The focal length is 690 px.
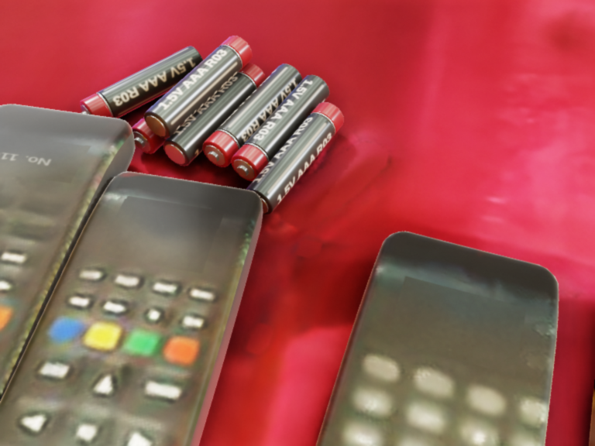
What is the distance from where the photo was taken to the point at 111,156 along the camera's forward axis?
186 millimetres

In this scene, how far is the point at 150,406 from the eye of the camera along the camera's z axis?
143mm

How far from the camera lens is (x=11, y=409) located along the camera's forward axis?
0.143m

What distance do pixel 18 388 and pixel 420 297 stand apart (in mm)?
90

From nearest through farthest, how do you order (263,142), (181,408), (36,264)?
(181,408) → (36,264) → (263,142)

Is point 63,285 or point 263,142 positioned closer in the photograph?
point 63,285

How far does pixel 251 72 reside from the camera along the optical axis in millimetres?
219

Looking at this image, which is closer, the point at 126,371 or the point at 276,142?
the point at 126,371

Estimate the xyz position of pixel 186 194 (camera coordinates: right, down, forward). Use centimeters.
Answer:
(-2.9, -0.7, 18.0)

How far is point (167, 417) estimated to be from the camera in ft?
0.466

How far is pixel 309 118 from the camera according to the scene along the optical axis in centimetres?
20.7

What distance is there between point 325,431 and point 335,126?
98mm

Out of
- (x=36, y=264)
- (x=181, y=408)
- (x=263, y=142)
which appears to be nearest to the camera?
(x=181, y=408)

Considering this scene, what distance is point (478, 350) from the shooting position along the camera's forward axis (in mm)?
152

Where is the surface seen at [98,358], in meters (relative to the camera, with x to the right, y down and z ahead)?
(-0.043, 0.029, 0.150)

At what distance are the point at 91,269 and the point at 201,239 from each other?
26mm

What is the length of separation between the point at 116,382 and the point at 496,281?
0.293 ft

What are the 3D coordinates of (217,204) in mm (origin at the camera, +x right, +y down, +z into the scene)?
(-20, -5, 177)

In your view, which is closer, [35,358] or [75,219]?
[35,358]

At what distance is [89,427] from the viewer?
0.462 ft

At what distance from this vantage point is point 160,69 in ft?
0.724

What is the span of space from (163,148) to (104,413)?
0.089 metres

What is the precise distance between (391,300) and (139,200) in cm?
6.9
